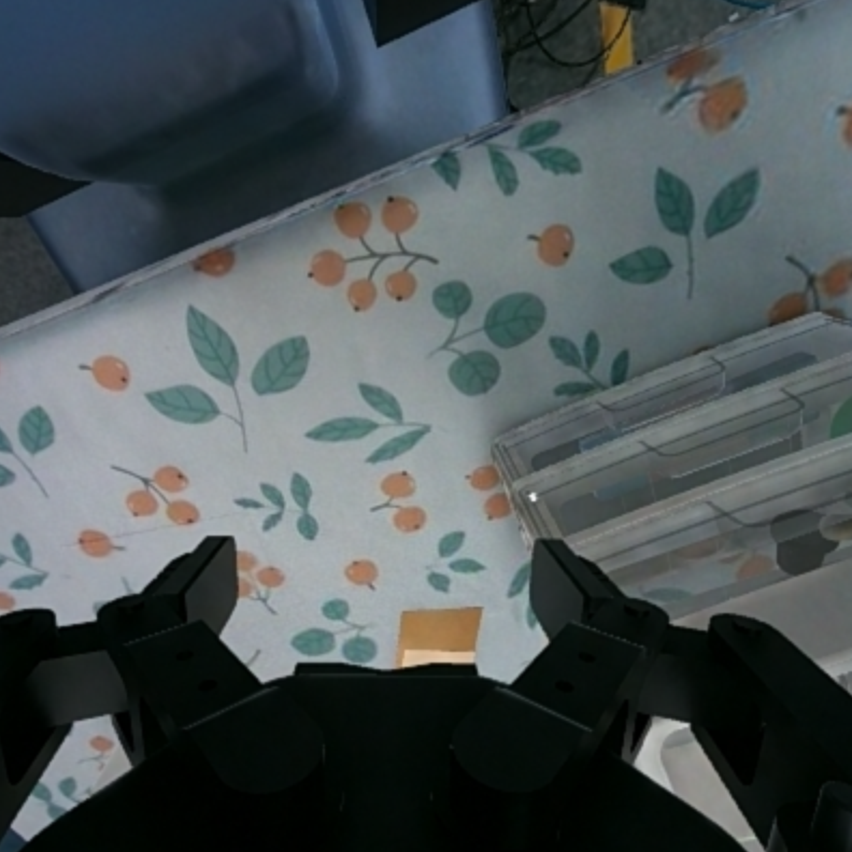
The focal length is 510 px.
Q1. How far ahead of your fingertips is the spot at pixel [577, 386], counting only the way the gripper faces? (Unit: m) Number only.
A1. 0.185

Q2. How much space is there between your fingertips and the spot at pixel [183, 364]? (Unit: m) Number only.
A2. 0.223

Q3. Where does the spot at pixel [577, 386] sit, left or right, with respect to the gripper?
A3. right

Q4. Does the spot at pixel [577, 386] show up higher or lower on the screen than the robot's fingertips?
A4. higher

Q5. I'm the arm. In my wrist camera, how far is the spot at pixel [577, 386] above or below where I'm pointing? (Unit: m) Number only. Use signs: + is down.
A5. -0.036

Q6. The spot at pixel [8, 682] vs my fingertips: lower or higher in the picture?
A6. lower

